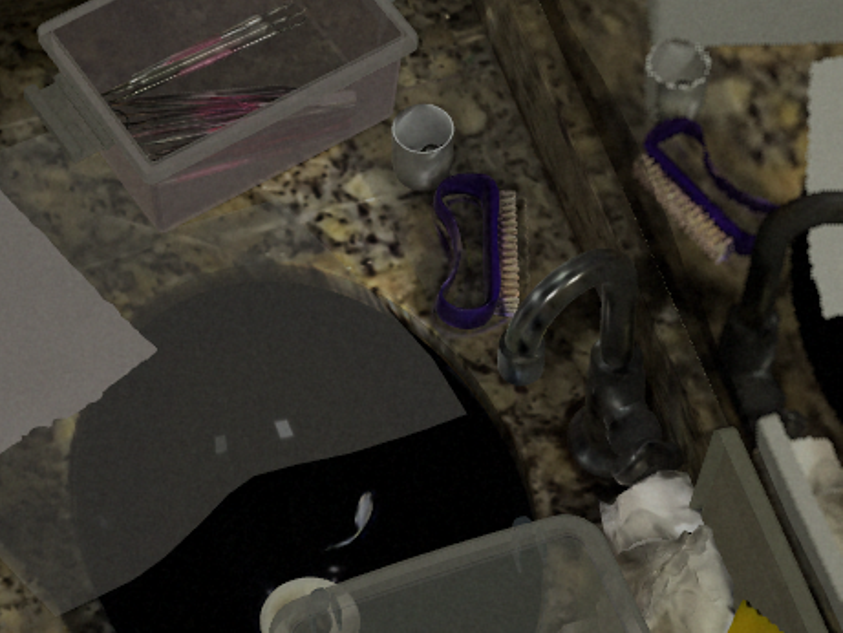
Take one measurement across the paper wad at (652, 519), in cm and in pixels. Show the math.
Real span ≈ 3.5 cm
Opposite edges: (637, 483), (662, 541)
Apparent span = √((662 − 637)² + (541 − 483)²) = 63 px
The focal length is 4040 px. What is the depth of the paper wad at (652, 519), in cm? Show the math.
Distance from the camera = focal length × real span / apparent span = 4040 × 3.5 / 63 = 224.4 cm
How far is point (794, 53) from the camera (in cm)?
195.1
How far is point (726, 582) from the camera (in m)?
2.207
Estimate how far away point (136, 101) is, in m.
2.483
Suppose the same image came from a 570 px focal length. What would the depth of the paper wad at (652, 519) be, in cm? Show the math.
Distance from the camera = focal length × real span / apparent span = 570 × 3.5 / 63 = 31.7 cm
